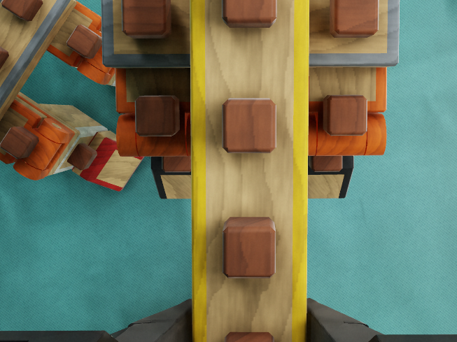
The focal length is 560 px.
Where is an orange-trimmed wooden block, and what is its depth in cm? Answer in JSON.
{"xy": [40, 136], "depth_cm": 30.5}
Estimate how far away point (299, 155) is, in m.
0.150
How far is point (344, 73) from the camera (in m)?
0.196
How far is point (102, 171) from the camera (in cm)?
37.5
